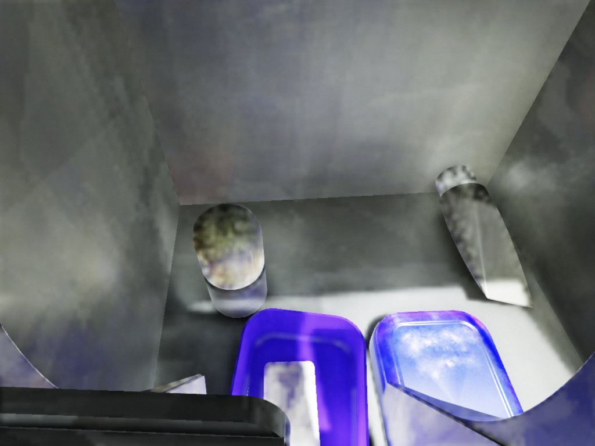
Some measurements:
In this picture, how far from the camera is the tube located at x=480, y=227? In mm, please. Roughly 240 millimeters.
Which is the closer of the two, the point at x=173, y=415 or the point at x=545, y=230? The point at x=173, y=415.
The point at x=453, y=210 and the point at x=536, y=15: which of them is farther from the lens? The point at x=453, y=210.
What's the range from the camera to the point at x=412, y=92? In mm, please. Roughly 225 millimeters.
